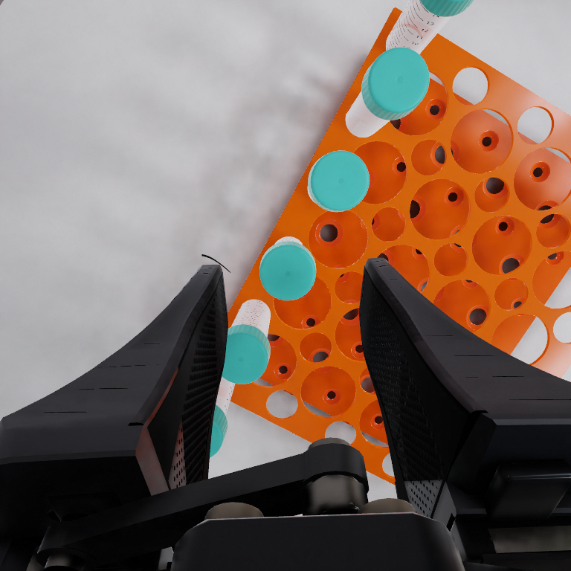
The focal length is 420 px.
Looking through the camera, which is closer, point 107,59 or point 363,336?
point 363,336

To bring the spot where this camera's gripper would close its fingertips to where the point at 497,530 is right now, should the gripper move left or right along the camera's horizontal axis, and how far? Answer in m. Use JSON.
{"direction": "right", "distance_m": 0.028}

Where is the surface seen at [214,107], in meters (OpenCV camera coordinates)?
(-0.043, -0.107, 0.253)

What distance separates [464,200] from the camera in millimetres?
252

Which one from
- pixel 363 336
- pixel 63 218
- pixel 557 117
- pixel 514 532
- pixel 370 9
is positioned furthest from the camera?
pixel 63 218

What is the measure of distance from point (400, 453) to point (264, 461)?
226 millimetres

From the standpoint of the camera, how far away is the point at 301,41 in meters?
0.246

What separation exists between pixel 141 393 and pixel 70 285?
241 millimetres

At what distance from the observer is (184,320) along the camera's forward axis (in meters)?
0.089

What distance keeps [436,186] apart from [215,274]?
186 millimetres

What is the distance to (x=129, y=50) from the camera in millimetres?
247

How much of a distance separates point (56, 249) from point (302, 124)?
6.82 inches

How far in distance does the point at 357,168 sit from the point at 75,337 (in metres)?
0.226

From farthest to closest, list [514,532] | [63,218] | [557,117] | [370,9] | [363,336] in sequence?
[63,218], [370,9], [557,117], [363,336], [514,532]

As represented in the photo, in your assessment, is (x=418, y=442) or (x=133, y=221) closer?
(x=418, y=442)

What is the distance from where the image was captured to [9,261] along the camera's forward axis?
27.1 centimetres

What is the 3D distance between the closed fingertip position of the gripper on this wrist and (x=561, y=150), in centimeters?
16.4

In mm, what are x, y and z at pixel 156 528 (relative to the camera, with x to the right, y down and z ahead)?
(-15, 29, 50)

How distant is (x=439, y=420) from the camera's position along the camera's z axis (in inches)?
2.60

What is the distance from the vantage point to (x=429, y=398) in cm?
7.1

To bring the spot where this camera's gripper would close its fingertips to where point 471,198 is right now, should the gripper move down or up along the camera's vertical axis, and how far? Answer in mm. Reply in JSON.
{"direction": "up", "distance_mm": 43}

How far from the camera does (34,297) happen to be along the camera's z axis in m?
0.275

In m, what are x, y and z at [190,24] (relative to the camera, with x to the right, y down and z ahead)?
(-0.055, -0.151, 0.245)

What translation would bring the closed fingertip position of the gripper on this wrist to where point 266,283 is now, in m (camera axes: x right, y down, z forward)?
(-0.009, -0.001, 0.026)

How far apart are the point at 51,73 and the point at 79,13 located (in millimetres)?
38

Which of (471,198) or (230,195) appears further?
(230,195)

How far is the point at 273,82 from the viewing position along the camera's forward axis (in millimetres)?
250
